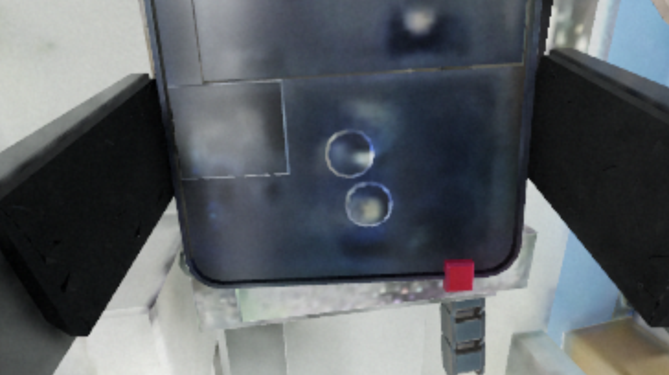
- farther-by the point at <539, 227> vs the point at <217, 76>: 6.7 inches
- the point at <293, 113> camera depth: 2.9 inches
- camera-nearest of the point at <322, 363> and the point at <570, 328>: The point at <322, 363>
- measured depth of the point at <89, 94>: 6.6 inches
